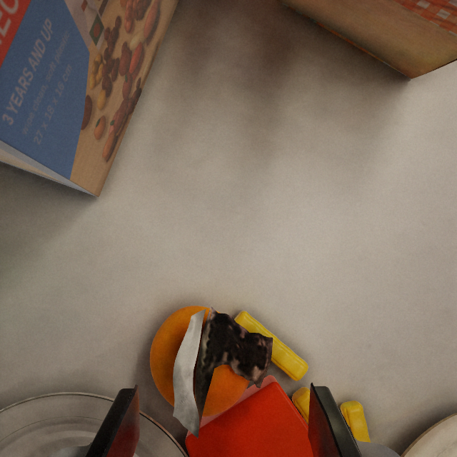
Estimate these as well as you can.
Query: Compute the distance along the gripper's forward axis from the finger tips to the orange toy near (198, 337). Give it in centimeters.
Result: 2.7 cm
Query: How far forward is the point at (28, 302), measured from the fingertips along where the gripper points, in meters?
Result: 0.079 m
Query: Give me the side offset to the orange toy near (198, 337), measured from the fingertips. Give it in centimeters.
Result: 1.2 cm left
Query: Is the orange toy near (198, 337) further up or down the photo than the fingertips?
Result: up
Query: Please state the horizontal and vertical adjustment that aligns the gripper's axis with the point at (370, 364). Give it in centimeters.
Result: 9.2 cm right; 2.8 cm down
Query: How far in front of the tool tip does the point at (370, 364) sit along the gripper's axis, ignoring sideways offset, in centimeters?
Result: 8.1 cm
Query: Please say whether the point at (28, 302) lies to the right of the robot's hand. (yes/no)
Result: no
